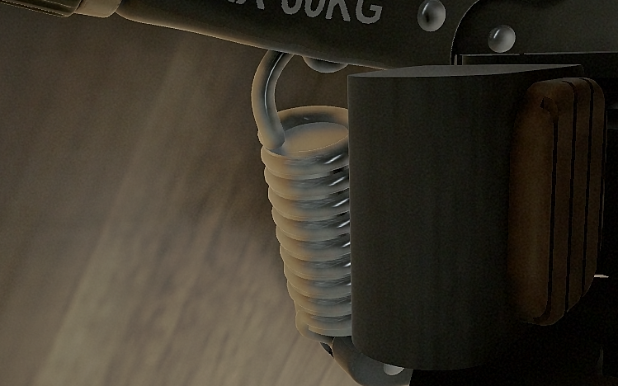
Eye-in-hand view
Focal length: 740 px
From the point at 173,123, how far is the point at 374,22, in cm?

5.0 cm

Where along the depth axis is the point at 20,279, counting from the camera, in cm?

12.3 cm

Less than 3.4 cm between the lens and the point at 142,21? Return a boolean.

false

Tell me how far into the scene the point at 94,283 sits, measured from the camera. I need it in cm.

12.8 cm

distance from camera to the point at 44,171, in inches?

4.7 in

